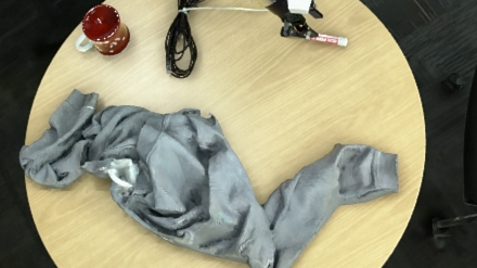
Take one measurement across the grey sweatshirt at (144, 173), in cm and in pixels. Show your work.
Physical span ≈ 71.9 cm
Endpoints: (21, 147), (332, 213)
Apparent span = √((332 - 21)² + (213 - 147)²) = 318 px
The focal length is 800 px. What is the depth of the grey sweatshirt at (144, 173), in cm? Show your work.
Distance from the camera = focal length × physical span / apparent span = 800 × 71.9 / 318 = 180.9 cm
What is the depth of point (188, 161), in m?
1.75
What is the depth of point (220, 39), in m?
1.88
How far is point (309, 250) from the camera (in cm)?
170.5
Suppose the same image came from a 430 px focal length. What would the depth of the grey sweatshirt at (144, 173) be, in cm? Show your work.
Distance from the camera = focal length × physical span / apparent span = 430 × 71.9 / 318 = 97.2 cm
